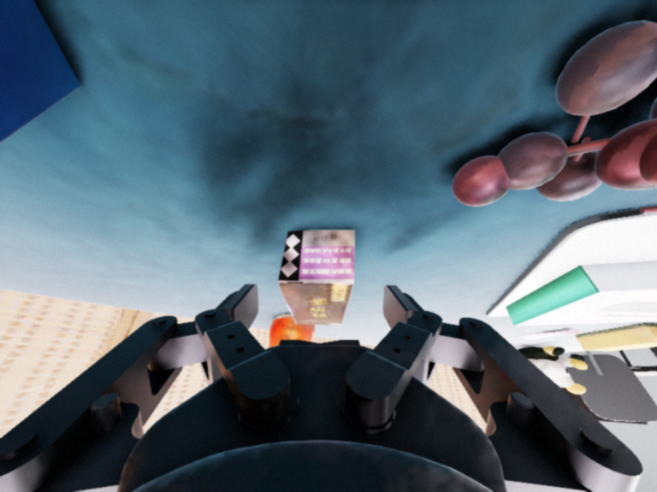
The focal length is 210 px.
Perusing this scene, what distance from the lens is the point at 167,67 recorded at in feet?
0.224

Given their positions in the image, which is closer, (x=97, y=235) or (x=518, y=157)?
(x=518, y=157)

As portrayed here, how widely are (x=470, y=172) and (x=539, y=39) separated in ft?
0.129

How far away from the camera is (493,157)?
86mm

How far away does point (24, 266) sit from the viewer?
0.607ft

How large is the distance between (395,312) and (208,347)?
0.093 meters

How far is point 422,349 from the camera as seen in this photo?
0.071 m

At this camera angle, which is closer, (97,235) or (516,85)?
(516,85)

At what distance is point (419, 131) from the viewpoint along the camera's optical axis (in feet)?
0.281

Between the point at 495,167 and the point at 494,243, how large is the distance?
0.310 feet

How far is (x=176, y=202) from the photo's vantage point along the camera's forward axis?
0.392 feet

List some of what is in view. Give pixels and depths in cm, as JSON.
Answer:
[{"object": "yellow sponge", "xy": [612, 336], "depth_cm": 38.7}, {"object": "white rectangular board", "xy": [612, 230], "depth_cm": 13.2}, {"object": "box", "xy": [327, 265], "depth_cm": 12.8}]

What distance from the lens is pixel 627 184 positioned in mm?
67

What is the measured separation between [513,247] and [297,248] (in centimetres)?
15.8

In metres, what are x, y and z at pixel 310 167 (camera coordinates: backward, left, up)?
(-0.100, 0.008, 0.037)

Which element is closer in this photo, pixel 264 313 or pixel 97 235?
pixel 97 235

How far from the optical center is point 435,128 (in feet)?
0.278

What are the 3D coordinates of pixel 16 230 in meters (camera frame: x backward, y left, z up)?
(-0.142, 0.206, 0.010)
